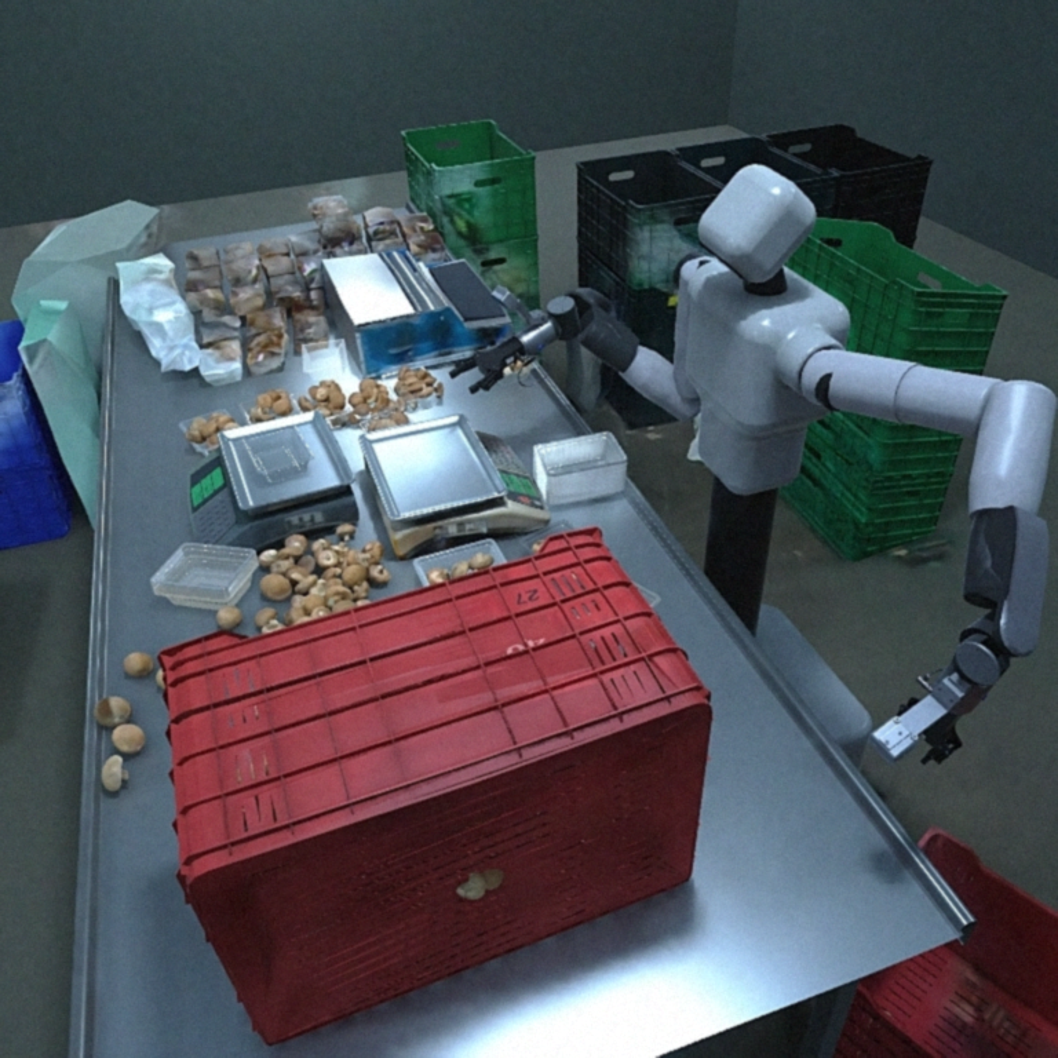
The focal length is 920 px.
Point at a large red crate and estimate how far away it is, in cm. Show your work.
Pixel: (327, 717)
Endpoints: (180, 862), (688, 662)
Size in pixels = √((688 - 180)² + (862 - 662)²) = 546 px
Real size ≈ 57.6 cm
Distance from the camera = focal length · real size / size in pixels = 920 · 57.6 / 546 = 97.1 cm
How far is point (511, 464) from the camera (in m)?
2.02
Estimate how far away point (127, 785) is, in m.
1.43
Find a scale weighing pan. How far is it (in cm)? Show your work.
Pixel: (418, 460)
Endpoints: (373, 479), (487, 453)
Size in pixels = √((487 - 373)² + (479 - 453)²) = 117 px
Real size ≈ 24.4 cm
Distance from the camera = focal length · real size / size in pixels = 920 · 24.4 / 117 = 191.9 cm
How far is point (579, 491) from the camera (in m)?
1.93
